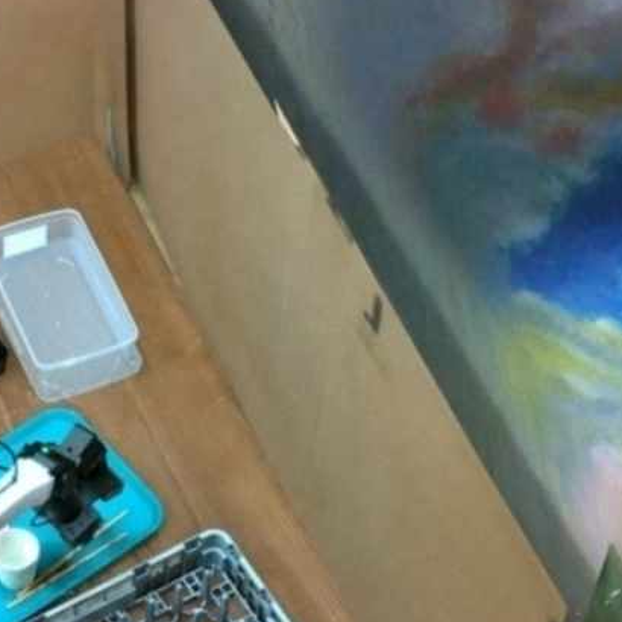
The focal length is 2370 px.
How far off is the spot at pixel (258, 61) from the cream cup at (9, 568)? 0.88 metres
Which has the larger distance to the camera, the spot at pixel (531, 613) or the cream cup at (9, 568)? the cream cup at (9, 568)
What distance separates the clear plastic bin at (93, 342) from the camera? 4.11 metres
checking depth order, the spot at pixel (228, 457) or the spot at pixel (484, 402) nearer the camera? the spot at pixel (484, 402)
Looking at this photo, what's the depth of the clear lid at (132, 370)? 4.08 metres
